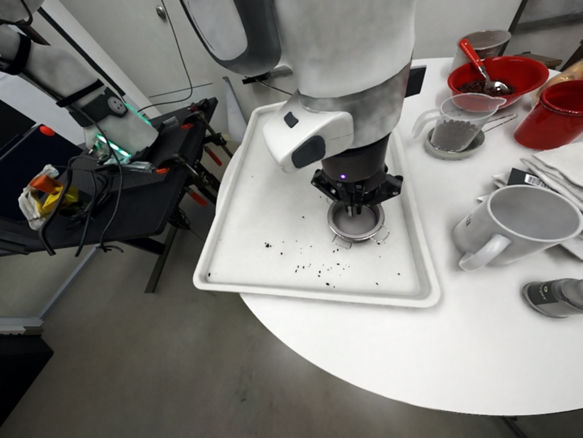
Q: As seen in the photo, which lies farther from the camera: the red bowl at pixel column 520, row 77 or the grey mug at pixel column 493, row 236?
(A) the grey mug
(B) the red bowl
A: (B)
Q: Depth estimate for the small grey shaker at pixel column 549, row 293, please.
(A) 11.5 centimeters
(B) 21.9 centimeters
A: (B)
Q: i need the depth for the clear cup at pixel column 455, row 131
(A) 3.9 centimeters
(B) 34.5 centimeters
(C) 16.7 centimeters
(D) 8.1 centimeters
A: (B)
